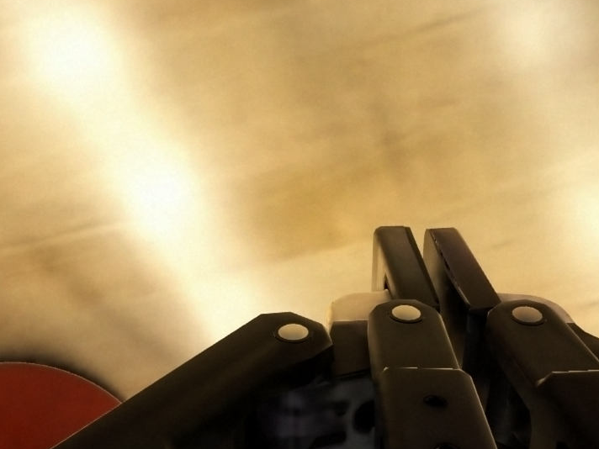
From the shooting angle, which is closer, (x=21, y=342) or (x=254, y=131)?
(x=254, y=131)

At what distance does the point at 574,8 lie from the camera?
0.182 m

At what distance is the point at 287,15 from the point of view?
0.180 metres

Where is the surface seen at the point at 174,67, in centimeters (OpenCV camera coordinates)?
(-3.0, -3.8, 18.5)

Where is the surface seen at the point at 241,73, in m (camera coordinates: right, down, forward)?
(-0.014, -0.036, 0.186)

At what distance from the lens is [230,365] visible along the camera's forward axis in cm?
11.0

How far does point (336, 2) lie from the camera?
0.179 meters

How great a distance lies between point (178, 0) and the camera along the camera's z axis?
178mm

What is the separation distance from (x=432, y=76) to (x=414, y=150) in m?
0.019

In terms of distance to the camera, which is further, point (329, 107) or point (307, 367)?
point (329, 107)

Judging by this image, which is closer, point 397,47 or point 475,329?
point 475,329

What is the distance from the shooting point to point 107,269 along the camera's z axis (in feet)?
0.687

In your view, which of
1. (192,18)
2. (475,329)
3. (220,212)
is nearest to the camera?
(475,329)

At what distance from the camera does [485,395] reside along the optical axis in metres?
0.131

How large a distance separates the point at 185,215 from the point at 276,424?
9.4 centimetres

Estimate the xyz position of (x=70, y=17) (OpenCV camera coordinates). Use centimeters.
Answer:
(-5.4, -4.8, 17.8)

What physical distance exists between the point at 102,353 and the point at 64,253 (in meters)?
0.033

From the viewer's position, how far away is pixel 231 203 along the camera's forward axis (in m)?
0.202

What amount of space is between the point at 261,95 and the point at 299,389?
9.2cm

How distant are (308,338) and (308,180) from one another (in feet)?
0.287

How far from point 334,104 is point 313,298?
0.056 meters

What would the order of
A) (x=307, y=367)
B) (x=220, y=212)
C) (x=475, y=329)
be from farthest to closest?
(x=220, y=212) > (x=475, y=329) > (x=307, y=367)

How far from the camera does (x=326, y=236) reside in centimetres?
20.7
